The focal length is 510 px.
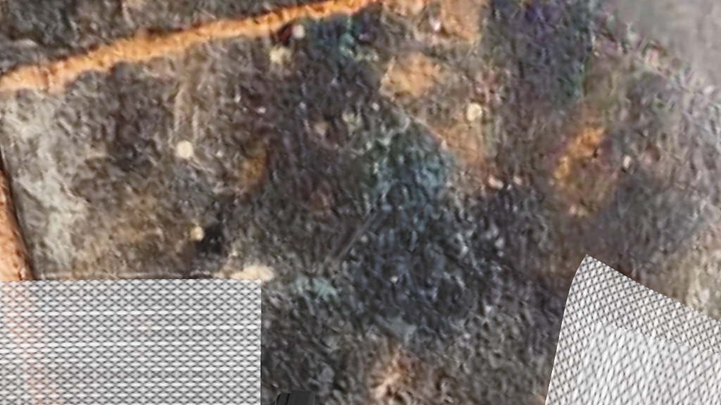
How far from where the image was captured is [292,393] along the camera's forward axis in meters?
0.15

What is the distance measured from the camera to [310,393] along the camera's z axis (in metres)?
0.15

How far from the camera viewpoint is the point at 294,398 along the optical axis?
148 millimetres

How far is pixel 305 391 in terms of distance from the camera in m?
0.15

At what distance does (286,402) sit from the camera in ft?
0.48

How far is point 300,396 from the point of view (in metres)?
0.15

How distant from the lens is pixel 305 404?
14.5 centimetres

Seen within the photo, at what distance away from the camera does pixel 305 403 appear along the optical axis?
14.6 centimetres

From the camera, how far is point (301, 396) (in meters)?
0.15
